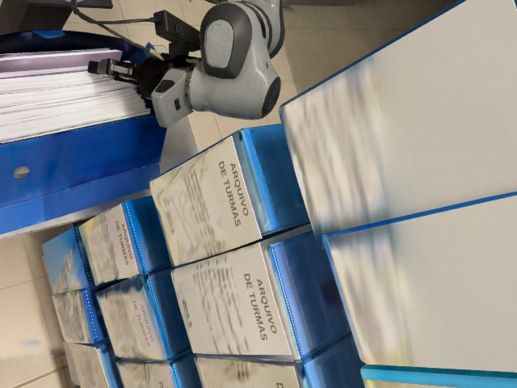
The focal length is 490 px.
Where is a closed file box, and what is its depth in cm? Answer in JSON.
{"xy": [208, 190], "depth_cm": 62.8}
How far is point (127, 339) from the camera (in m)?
0.949
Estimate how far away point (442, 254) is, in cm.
39.1
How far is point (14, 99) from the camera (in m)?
0.816
